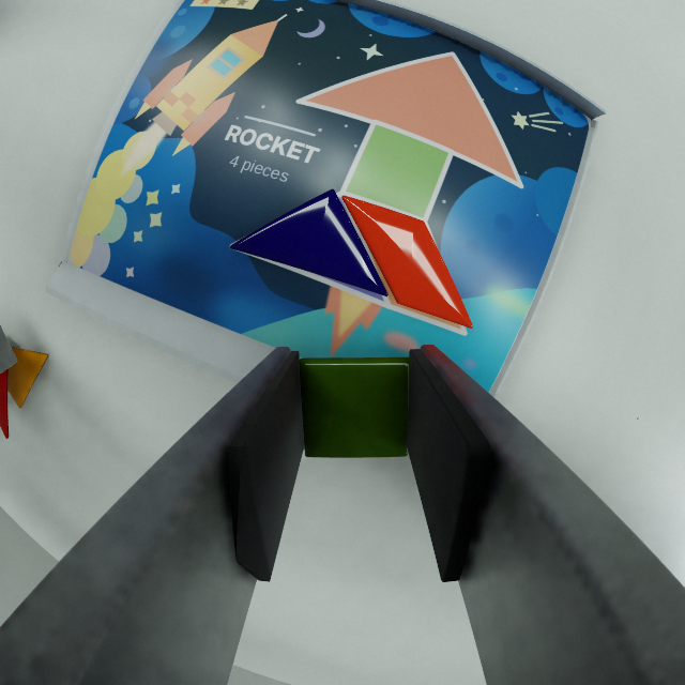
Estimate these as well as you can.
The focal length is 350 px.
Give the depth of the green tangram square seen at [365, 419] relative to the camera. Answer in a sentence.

The camera is 0.092 meters from the green tangram square seen at [365, 419].

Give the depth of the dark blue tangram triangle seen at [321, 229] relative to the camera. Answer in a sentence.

The camera is 0.111 meters from the dark blue tangram triangle seen at [321, 229].

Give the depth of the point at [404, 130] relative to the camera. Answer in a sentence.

The camera is 0.105 meters from the point at [404, 130].

